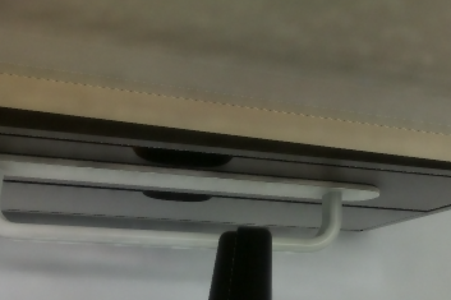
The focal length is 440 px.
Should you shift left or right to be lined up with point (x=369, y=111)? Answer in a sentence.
Point (x=369, y=111) is positioned to the gripper's right.
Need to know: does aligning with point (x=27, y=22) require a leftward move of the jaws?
Yes.
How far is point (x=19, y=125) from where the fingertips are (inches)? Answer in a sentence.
The Euclidean distance from the gripper fingertips to point (x=19, y=125) is 4.3 inches.
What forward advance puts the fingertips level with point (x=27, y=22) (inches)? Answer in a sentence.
Only counting the approach direction, point (x=27, y=22) is forward of the fingertip plane by 1.2 inches.
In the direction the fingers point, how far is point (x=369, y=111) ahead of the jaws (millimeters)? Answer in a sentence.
In the pointing direction, the distance still to close between the jaws and point (x=369, y=111) is 57 millimeters.
